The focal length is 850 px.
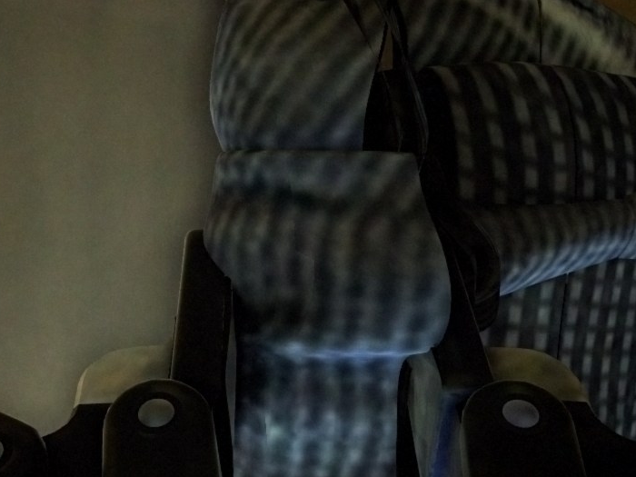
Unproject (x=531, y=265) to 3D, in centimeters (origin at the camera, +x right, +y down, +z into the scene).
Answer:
(3.4, 0.4, 13.8)

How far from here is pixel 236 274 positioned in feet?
0.392

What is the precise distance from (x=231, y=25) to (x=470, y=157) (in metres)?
0.043

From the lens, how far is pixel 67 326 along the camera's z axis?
13.5 centimetres

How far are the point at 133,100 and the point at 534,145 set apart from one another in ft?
0.220

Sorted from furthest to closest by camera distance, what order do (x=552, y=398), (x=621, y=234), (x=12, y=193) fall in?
(x=621, y=234), (x=12, y=193), (x=552, y=398)

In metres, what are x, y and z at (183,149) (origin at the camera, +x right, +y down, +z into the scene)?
(-0.023, -0.015, 0.146)

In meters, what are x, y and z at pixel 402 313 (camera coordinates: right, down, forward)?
(0.011, 0.010, 0.109)

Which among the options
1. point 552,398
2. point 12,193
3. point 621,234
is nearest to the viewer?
point 552,398

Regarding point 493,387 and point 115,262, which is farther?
point 115,262

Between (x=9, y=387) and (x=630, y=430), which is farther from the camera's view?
(x=630, y=430)

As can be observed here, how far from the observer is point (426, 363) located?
0.369 ft

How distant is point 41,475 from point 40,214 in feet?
0.170

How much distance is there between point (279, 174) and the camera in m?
0.118

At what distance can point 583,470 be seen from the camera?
0.297ft

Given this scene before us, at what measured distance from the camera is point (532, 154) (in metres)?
0.144

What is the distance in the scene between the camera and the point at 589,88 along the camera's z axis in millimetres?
156

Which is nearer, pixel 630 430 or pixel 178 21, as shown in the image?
pixel 178 21

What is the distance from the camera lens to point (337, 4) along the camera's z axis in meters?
0.125

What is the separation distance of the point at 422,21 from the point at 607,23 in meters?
0.061

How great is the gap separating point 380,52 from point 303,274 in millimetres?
36

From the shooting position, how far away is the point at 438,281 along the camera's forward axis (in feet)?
0.356

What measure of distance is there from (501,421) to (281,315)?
3.3 cm
